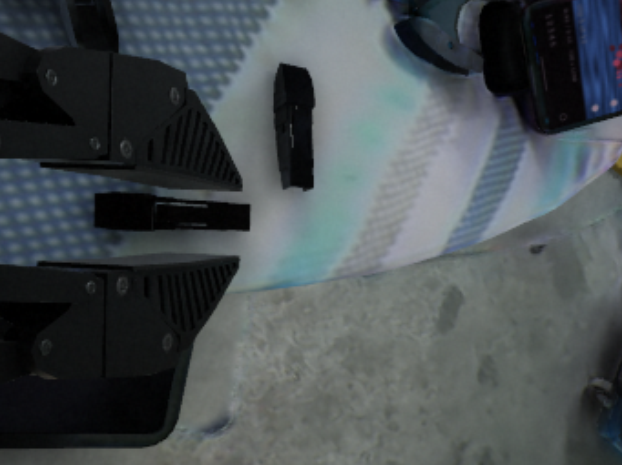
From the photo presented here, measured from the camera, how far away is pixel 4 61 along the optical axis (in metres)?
0.12

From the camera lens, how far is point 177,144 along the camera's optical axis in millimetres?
168

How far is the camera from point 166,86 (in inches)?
6.41

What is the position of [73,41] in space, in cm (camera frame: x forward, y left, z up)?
(21.3, 7.6, 6.3)

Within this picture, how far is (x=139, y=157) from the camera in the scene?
0.15 m

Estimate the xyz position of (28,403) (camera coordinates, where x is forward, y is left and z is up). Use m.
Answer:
(0.763, 0.331, -0.209)

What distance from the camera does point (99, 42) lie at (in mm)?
220

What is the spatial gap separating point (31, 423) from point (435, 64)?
0.61 m

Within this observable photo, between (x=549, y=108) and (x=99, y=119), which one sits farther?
(x=549, y=108)

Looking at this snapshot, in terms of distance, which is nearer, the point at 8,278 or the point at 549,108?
the point at 8,278

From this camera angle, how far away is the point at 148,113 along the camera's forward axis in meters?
0.15

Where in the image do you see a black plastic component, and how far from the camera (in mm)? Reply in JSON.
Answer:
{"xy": [104, 33], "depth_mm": 222}

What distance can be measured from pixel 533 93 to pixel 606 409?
1.46 m

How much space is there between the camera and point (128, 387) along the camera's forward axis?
34.28 inches

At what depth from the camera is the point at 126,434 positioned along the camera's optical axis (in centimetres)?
69.6

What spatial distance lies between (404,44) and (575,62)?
0.10 meters

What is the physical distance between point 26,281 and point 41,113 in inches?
1.39
